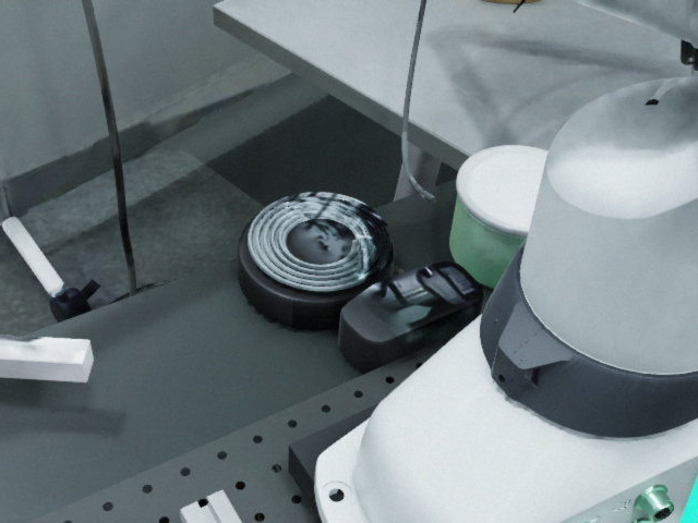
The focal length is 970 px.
Q1. Estimate depth: the black rounded box at (x=364, y=339).
A1. 66.2 centimetres.

Q2. Quick one: the point at (x=437, y=283) or the point at (x=539, y=274), which is farther out from the camera?
A2. The point at (x=437, y=283).

Q3. How far does the camera sit from the point at (x=693, y=448)?
A3. 47.2 centimetres.

Q4. Tell me if the point at (x=562, y=133) is nearer to the camera than 100 centimetres.
A4. Yes.

Q5. I need to know which of the point at (x=400, y=450) and the point at (x=603, y=129) is farther from the camera.
A5. The point at (x=400, y=450).

Q6. Tell me how far into the scene the point at (x=356, y=275) sits, measured from the camera.
A6. 70.3 centimetres.

